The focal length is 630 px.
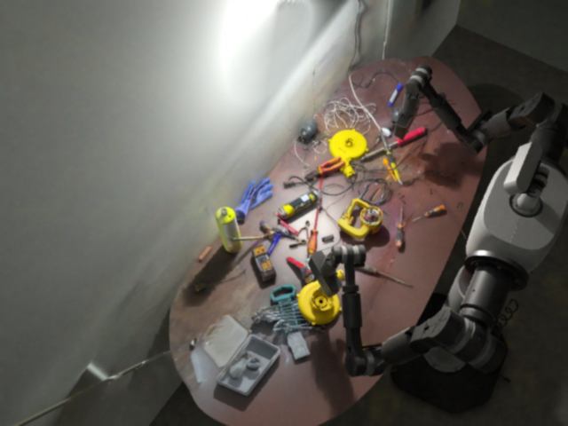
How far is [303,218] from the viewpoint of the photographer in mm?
2499

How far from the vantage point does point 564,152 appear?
344.1cm

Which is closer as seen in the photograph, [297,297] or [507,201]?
[507,201]

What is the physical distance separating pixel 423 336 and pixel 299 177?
3.506 feet

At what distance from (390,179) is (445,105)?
16.49 inches

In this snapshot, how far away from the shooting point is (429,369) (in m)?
2.89

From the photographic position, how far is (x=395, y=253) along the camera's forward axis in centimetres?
240.3

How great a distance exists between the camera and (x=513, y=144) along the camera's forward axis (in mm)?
3485

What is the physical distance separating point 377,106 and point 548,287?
49.38 inches

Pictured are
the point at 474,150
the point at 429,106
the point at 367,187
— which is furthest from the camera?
the point at 429,106

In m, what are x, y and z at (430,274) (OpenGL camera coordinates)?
(0.547, -0.230, -2.353)

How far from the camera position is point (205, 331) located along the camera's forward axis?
2299 millimetres

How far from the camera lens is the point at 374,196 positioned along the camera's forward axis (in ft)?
8.29

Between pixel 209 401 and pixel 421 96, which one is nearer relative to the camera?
pixel 209 401

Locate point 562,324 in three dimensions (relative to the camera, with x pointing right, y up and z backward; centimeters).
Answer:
(131.5, -52.6, -298.4)

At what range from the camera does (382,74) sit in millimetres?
2826

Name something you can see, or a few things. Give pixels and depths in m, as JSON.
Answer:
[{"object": "translucent plastic box lid", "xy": [224, 347], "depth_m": 2.242}, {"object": "blue glove", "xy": [249, 191], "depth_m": 2.511}]

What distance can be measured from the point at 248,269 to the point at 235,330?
0.25m
